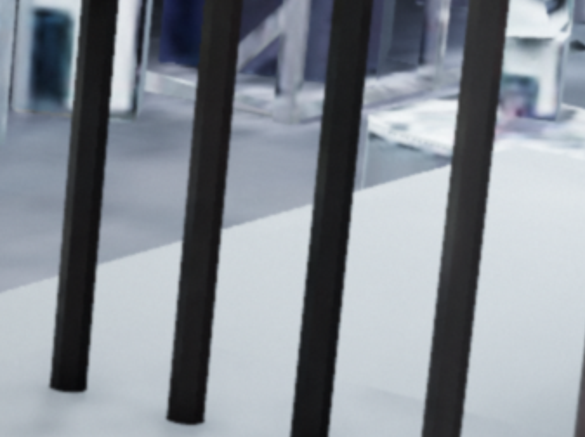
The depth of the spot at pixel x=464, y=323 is 48 cm.
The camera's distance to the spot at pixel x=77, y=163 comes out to 51 cm.
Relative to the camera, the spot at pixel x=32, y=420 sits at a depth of 51 cm.
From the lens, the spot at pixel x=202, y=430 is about 51 cm away.
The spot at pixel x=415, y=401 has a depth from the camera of 54 cm.
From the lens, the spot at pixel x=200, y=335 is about 51 cm away.
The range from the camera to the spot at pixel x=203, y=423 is 51 cm.
